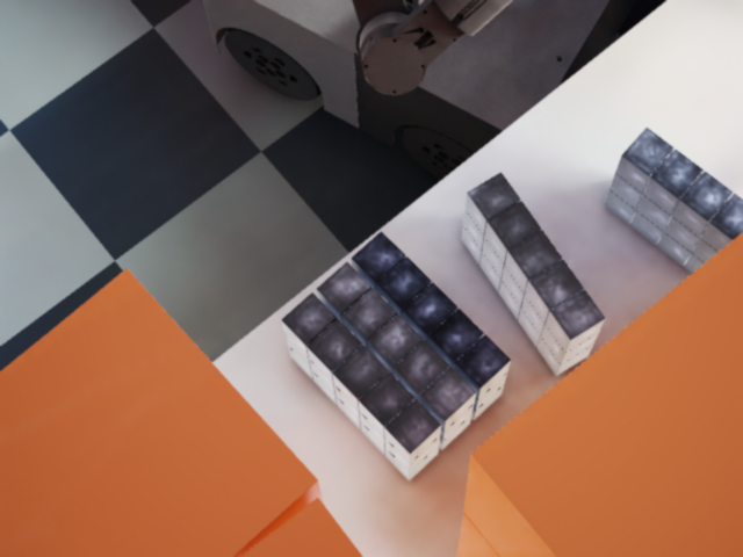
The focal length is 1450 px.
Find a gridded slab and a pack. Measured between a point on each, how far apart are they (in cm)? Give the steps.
Gridded slab: pixel (525, 274), depth ≈ 148.1 cm
Pack: pixel (348, 385), depth ≈ 144.8 cm
Offset across the image ≈ 21.1 cm
Depth offset = 148.1 - 144.8 = 3.3 cm
Total distance = √(offset across the image² + depth offset²) = √(21.1² + 3.3²) = 21.4 cm
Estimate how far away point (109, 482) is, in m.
1.06
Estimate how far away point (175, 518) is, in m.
1.05
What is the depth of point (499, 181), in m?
1.51
